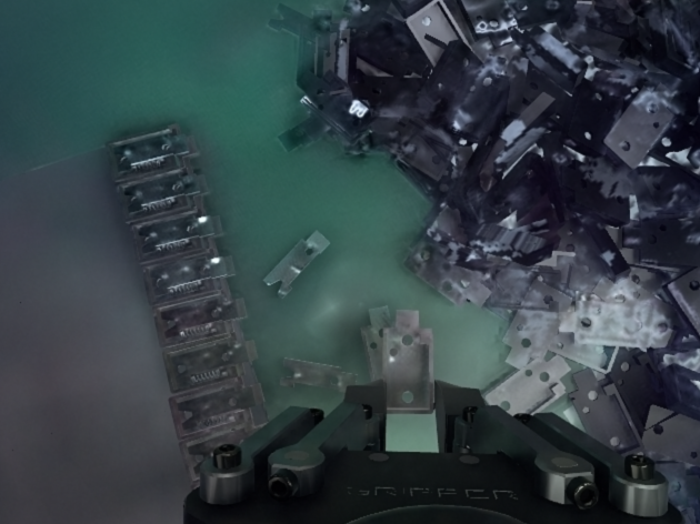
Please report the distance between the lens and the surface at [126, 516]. The depth is 10.4 inches.
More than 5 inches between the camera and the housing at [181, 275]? Yes.
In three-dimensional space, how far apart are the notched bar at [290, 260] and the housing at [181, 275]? Roughly 1.9 inches.
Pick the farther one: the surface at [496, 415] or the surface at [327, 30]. The surface at [327, 30] is more distant.
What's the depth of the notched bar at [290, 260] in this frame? 10.6 inches.
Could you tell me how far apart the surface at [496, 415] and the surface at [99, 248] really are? Close to 7.9 inches.
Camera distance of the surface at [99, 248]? It's 10.9 inches away.
